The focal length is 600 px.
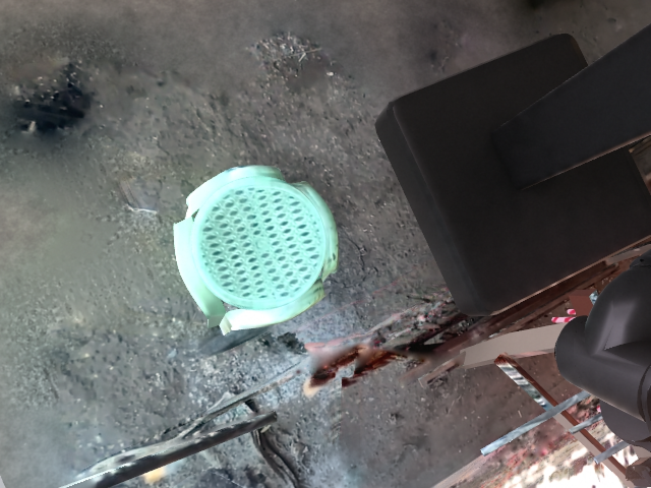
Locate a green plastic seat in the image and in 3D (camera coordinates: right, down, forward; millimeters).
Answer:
[239, 248], at (-172, 9, 1197)

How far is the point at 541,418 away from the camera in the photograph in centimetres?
98.7

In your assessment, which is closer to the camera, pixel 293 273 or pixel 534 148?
pixel 293 273

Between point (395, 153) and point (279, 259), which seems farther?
point (395, 153)

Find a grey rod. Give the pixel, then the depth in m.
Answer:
[495,443], 0.968 m

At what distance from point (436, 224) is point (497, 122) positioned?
0.30 m

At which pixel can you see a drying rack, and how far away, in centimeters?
(507,349), 132.8 centimeters

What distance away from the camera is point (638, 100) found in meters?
1.03

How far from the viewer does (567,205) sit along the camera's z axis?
151.7 centimetres

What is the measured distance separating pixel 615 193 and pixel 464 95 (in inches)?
18.57

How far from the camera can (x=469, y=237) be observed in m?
1.46

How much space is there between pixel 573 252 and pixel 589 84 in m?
0.52

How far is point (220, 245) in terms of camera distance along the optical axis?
3.890ft

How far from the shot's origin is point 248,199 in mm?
1205

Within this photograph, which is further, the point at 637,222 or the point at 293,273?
the point at 637,222

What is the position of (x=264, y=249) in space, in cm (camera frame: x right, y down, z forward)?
(-12.2, 1.1, 120.7)

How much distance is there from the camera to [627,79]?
1031 millimetres

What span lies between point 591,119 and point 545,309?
0.70 m

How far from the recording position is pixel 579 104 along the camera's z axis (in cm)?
116.3

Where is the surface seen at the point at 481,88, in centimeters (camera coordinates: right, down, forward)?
(39.6, -39.3, 151.6)
